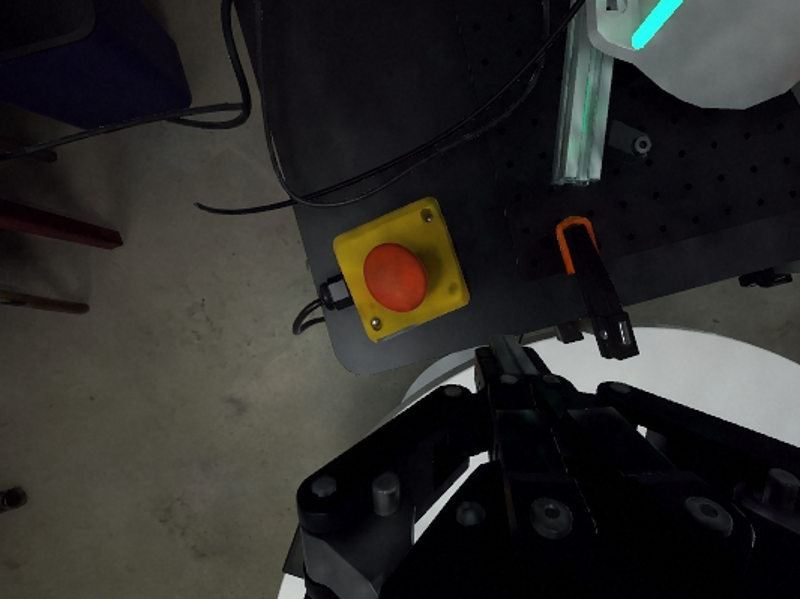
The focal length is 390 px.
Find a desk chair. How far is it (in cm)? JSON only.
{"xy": [9, 497], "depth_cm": 113.0}
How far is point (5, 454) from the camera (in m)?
1.156
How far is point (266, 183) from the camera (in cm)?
112.5
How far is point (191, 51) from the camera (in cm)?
109.2
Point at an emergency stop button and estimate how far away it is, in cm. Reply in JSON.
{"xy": [396, 293], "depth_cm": 20.4}
